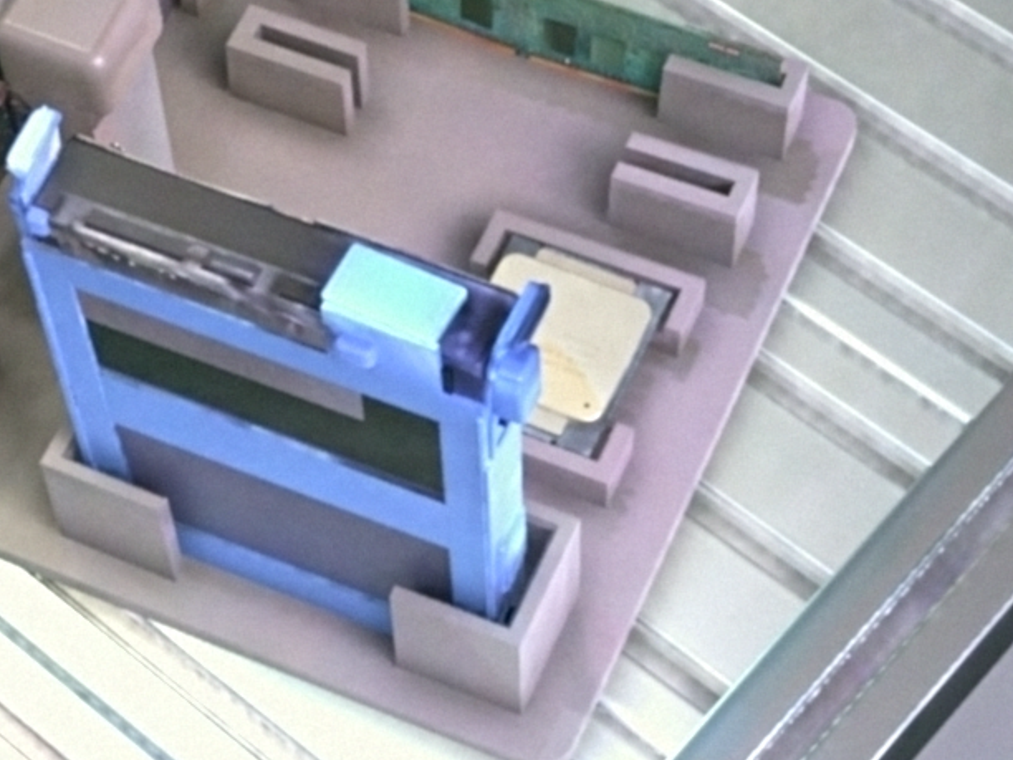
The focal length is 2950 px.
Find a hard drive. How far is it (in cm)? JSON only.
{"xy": [212, 338], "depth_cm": 63.4}
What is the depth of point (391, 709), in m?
0.727
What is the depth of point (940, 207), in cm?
78.3
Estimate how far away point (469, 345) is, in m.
0.597
